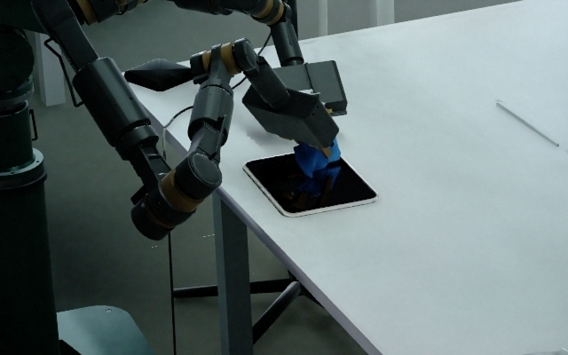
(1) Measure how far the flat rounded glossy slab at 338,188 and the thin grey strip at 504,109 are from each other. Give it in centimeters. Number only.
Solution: 44
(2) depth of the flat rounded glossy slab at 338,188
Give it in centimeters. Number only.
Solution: 352
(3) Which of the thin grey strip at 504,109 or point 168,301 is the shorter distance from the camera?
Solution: thin grey strip at 504,109
